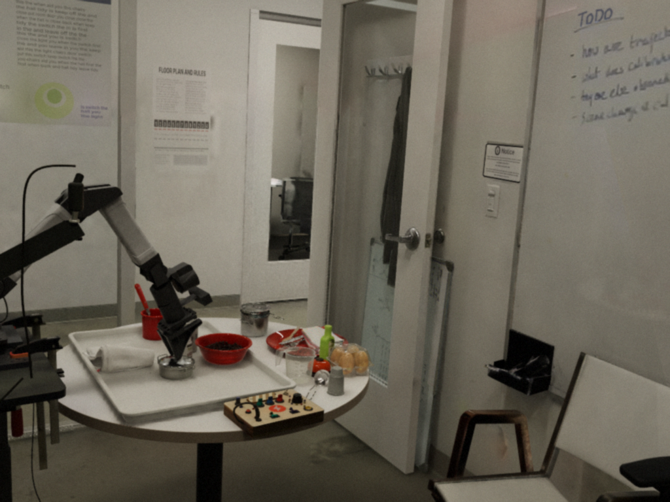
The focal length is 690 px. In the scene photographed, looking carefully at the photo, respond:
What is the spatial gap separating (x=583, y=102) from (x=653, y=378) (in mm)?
866

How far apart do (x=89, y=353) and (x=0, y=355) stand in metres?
0.404

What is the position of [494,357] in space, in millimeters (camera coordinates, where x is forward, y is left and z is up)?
(2586, -600, -398)

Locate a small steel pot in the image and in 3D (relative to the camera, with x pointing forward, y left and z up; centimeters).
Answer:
[171,376], at (181.8, 43.2, -33.0)

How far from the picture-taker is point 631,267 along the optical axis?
2047mm

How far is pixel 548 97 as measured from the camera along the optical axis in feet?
7.521

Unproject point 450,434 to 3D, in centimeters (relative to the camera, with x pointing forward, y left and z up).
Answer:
(283.4, -47.4, -75.4)

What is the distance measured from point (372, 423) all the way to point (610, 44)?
183.8cm

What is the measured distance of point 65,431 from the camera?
3049 mm

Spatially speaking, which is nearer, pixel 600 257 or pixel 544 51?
pixel 600 257

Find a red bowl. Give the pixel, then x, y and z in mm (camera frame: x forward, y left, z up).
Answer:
(220, 357), at (1928, 319, -299)

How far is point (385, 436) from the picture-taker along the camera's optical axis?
2991 mm

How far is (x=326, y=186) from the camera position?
3343 mm

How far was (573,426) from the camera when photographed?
6.945 feet

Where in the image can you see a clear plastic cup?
(299, 363)

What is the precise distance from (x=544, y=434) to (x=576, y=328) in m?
0.417

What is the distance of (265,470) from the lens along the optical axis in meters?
2.863

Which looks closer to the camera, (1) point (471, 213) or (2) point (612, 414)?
(2) point (612, 414)

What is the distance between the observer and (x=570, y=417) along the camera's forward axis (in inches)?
83.92

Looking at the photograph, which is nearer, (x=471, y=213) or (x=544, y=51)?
(x=544, y=51)
